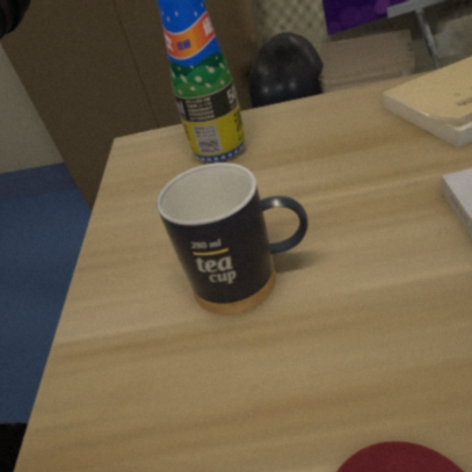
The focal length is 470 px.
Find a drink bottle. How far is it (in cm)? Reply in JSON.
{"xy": [211, 80], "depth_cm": 50.8}
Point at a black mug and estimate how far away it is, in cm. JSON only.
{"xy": [208, 247], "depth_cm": 34.4}
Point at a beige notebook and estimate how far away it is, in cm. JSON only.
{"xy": [458, 103], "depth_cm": 53.1}
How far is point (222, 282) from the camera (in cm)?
37.0
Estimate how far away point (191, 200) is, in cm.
39.5
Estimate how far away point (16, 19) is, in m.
0.533
